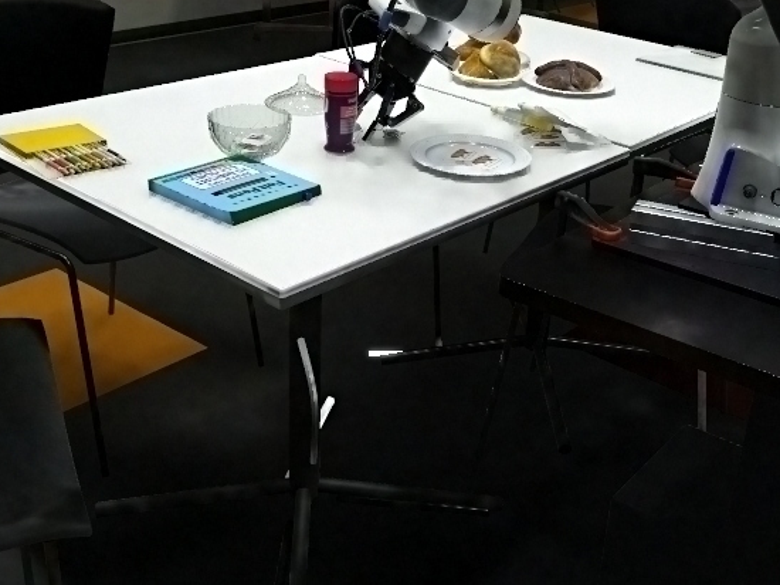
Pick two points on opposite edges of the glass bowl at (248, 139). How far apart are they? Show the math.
True size ≈ 11.5 cm
Edge pixels: (210, 132), (290, 132)
Size in pixels = 290 − 210 = 80 px
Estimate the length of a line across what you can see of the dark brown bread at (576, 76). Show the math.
True size ≈ 14.0 cm
Edge pixels: (534, 71), (600, 79)
Size in pixels = √((600 − 534)² + (79 − 71)²) = 66 px
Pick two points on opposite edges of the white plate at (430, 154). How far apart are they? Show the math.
True size ≈ 18.9 cm
Edge pixels: (409, 148), (531, 161)
Size in pixels = √((531 − 409)² + (161 − 148)²) = 123 px
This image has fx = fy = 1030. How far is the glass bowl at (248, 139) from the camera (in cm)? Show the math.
Depth = focal length × true size / size in pixels = 1030 × 11.5 / 80 = 148.1 cm
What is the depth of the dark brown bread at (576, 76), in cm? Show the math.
Depth = focal length × true size / size in pixels = 1030 × 14.0 / 66 = 218.5 cm
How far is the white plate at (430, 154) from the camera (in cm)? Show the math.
Depth = focal length × true size / size in pixels = 1030 × 18.9 / 123 = 158.3 cm
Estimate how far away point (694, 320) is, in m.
1.134
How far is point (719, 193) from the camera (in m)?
1.263
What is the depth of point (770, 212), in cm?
124.6
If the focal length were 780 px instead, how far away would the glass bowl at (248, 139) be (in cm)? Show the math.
Depth = focal length × true size / size in pixels = 780 × 11.5 / 80 = 112.1 cm
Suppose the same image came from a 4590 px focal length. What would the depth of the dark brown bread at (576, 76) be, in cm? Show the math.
Depth = focal length × true size / size in pixels = 4590 × 14.0 / 66 = 973.6 cm
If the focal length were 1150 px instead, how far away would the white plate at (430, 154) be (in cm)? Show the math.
Depth = focal length × true size / size in pixels = 1150 × 18.9 / 123 = 176.7 cm
